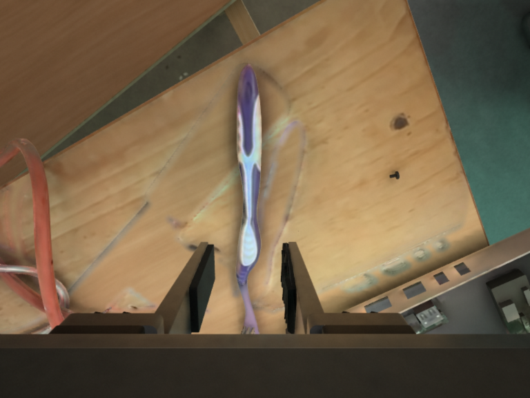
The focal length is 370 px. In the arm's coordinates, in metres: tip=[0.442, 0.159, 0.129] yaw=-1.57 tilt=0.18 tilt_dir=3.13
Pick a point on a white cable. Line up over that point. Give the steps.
White cable: pixel (28, 271)
Going straight down, the gripper lands at: (250, 232)
Gap right in the image ≈ -0.136 m
Gap up in the image ≈ -0.028 m
Image right, in the arm's axes = (cos(yaw), sin(yaw)) = (cos(-1.57), sin(-1.57)) = (0.001, -1.000)
Image up, in the arm's axes = (-sin(yaw), cos(yaw)) = (1.000, 0.001)
Move = gap right × image right + gap up × image up = -0.136 × (0.001, -1.000) + (-0.028) × (1.000, 0.001) = (-0.028, 0.136) m
Target = tip + move = (0.442, 0.159) + (-0.028, 0.136) = (0.414, 0.295) m
Length of the move = √((-0.028)² + 0.136²) = 0.139 m
Lined up before the move (within 0.02 m)? 0.139 ≥ 0.02, so no
